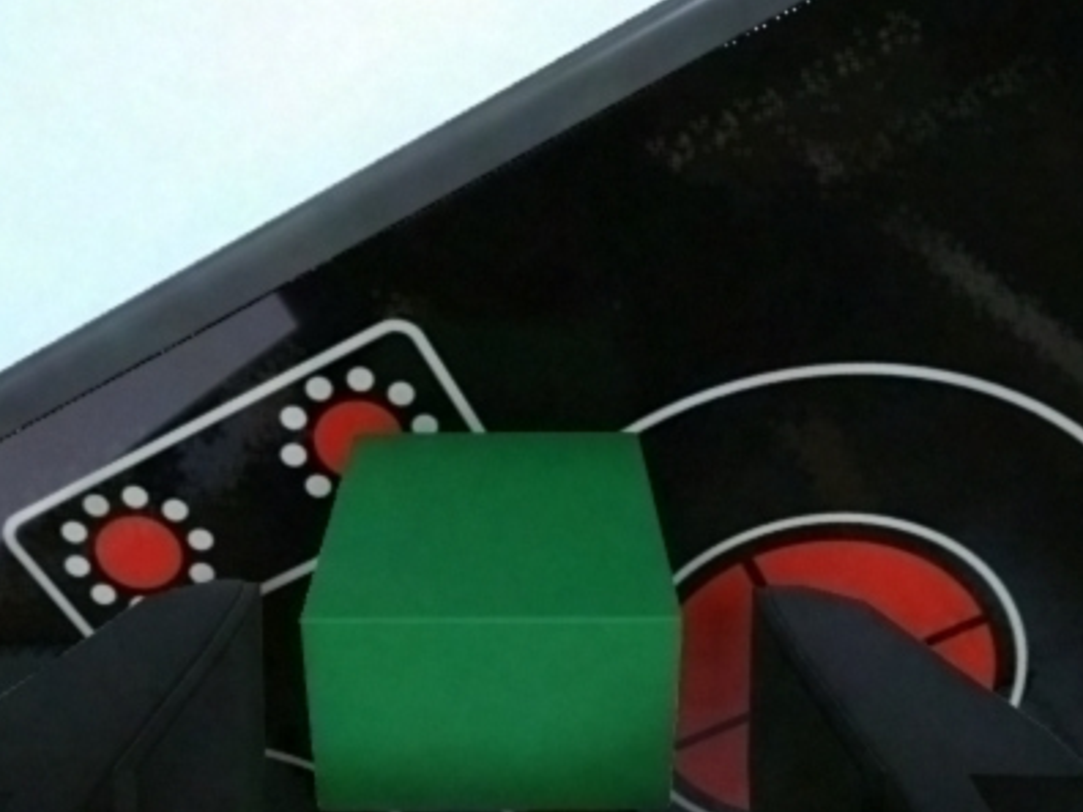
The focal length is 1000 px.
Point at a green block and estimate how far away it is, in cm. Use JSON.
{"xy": [529, 580], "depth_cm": 10.5}
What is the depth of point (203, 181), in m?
0.127
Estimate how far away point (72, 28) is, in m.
0.120
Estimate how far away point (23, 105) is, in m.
0.123
